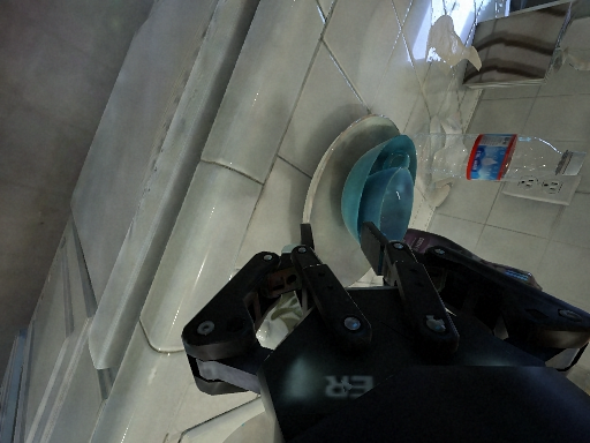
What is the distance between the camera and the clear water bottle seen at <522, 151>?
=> 28.5 centimeters.
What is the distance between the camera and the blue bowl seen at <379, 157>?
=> 30.4 centimeters.
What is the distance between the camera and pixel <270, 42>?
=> 18.1 centimeters.
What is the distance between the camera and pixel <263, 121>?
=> 18.6 centimeters.
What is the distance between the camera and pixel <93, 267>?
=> 37.1 centimeters.
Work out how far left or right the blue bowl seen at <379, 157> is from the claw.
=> 8.5 centimeters to the right.
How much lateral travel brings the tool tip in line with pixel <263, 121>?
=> 5.4 centimeters to the left.
